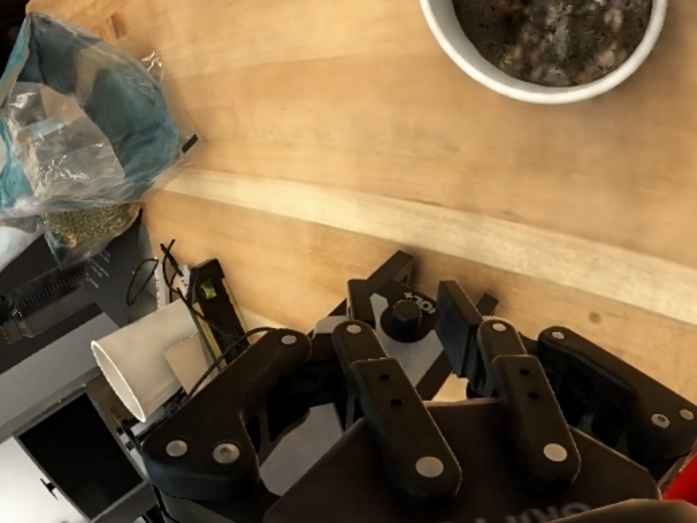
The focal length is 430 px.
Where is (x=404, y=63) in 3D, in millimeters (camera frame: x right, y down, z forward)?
(29, -97, 197)

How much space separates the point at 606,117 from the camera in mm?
151

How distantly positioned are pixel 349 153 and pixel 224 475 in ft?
0.660

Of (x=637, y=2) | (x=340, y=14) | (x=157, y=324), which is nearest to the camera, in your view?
(x=637, y=2)

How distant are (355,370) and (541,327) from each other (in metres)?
0.154

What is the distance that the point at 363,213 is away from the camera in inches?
10.09

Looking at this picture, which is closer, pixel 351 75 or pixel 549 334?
pixel 549 334

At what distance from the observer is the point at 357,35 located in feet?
0.670

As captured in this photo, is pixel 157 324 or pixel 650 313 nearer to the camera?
pixel 650 313

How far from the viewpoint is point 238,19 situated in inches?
9.63

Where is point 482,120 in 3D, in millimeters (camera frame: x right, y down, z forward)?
(62, -65, 187)

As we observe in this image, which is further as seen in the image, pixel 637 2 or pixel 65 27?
pixel 65 27

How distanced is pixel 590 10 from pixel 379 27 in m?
0.112

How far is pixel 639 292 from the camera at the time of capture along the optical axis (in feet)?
0.561

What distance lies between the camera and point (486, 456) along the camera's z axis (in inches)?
3.08

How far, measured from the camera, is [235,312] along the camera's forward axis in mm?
395

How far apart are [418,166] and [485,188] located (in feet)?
0.124

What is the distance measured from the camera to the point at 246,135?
0.288m

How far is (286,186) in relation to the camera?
286mm

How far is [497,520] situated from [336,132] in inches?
8.53

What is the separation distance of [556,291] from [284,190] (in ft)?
0.603

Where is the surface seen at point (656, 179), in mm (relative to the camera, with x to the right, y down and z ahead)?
(129, -35, 148)

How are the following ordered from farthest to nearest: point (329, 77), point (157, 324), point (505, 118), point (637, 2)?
point (157, 324) > point (329, 77) > point (505, 118) > point (637, 2)
